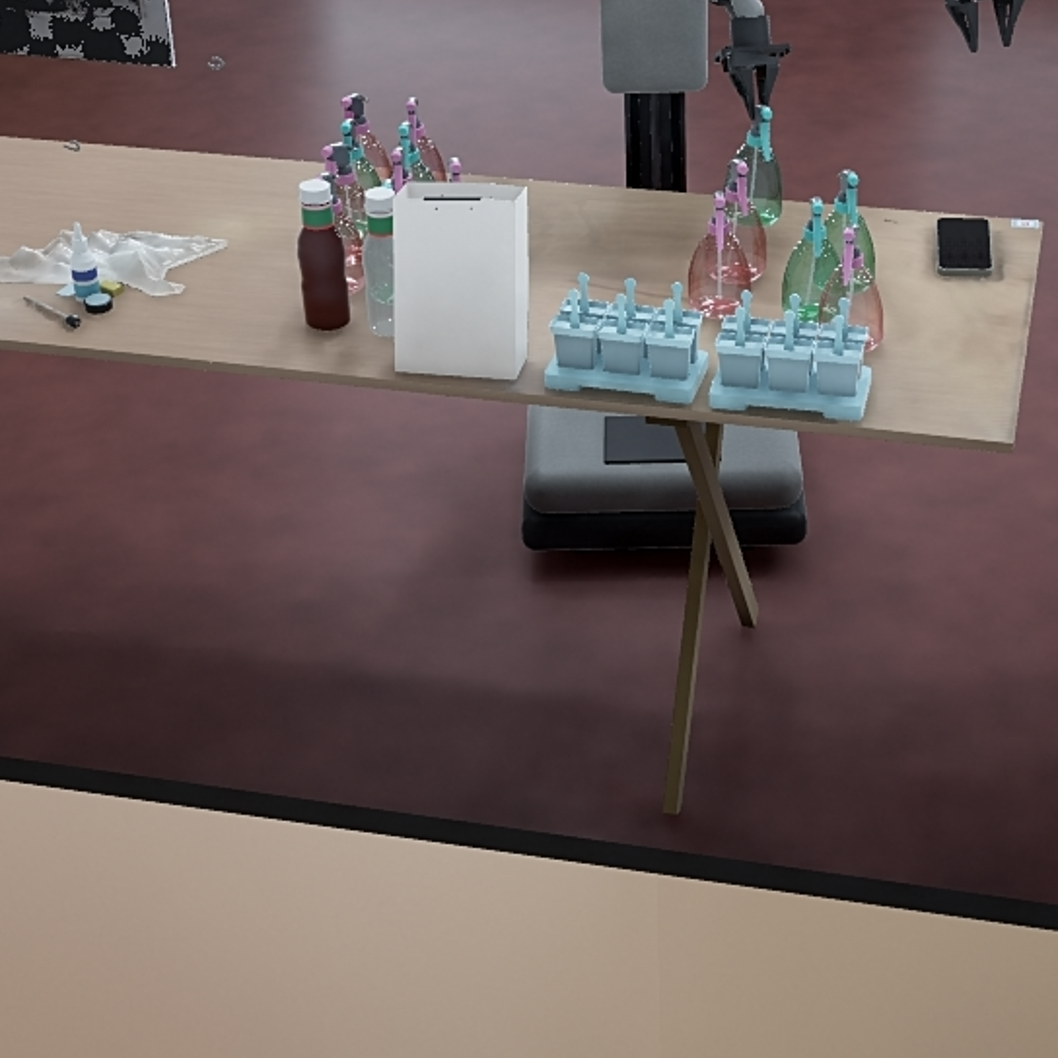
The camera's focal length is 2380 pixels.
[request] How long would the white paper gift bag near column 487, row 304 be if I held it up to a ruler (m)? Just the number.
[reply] 0.26
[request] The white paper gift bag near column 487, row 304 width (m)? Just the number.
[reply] 0.18
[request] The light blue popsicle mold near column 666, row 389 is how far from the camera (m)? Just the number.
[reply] 3.11
